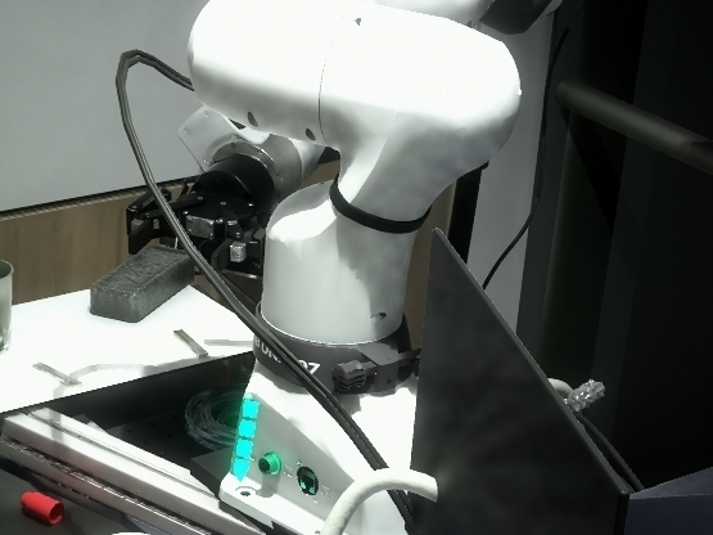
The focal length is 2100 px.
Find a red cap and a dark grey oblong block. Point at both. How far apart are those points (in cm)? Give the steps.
Red cap: pixel (32, 500), depth ≈ 170.5 cm
Dark grey oblong block: pixel (132, 287), depth ≈ 193.9 cm
Difference across the image ≈ 18.6 cm
Depth difference = 193.9 − 170.5 = 23.4 cm
Straight-line distance = √(difference across the image² + depth difference²) = √(18.6² + 23.4²) = 29.9 cm
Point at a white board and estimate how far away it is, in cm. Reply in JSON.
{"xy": [36, 363], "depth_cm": 183.4}
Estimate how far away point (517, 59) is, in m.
2.61
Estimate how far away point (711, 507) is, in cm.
152.2
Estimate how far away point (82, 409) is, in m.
1.89
